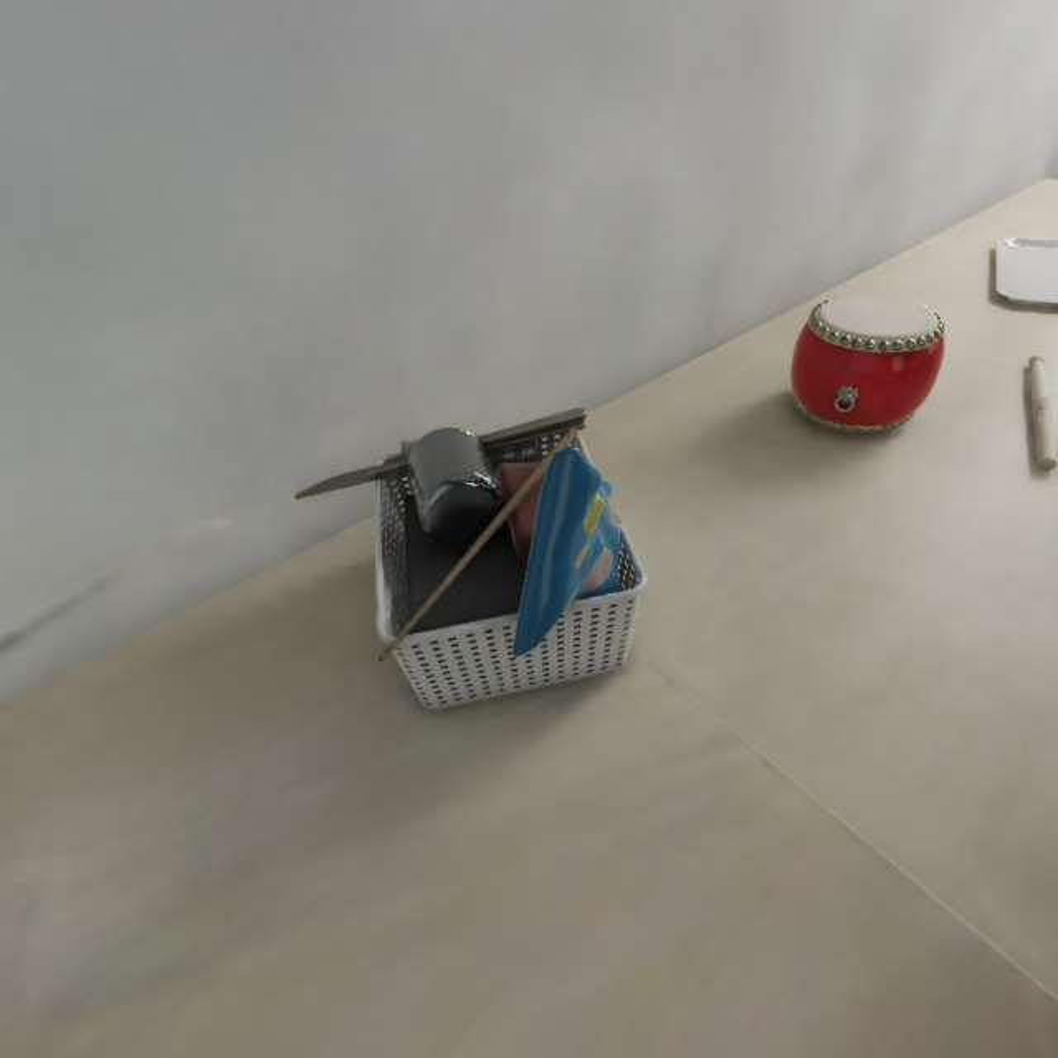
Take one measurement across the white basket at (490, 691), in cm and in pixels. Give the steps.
Physical span ≈ 17.3 cm
Edge pixels: (420, 699), (646, 583)
Span in pixels = √((646 − 420)² + (699 − 583)²) = 254 px
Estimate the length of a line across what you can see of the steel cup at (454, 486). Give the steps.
Physical span ≈ 6.0 cm
Edge pixels: (416, 504), (492, 469)
Span in pixels = √((492 − 416)² + (504 − 469)²) = 84 px
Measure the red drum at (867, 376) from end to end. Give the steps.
Physical span ≈ 14.6 cm
Edge pixels: (867, 294), (867, 431)
Span in pixels = 431 − 294 = 137 px
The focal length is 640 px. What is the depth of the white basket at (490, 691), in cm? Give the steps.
Depth = focal length × physical span / span in pixels = 640 × 17.3 / 254 = 43.6 cm
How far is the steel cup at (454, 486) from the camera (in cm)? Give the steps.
Depth = focal length × physical span / span in pixels = 640 × 6.0 / 84 = 45.7 cm
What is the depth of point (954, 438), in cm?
64.6
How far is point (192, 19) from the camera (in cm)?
37.0
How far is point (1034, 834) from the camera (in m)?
0.362
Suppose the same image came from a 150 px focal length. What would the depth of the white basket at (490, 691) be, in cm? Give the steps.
Depth = focal length × physical span / span in pixels = 150 × 17.3 / 254 = 10.2 cm
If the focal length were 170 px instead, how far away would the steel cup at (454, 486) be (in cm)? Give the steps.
Depth = focal length × physical span / span in pixels = 170 × 6.0 / 84 = 12.1 cm
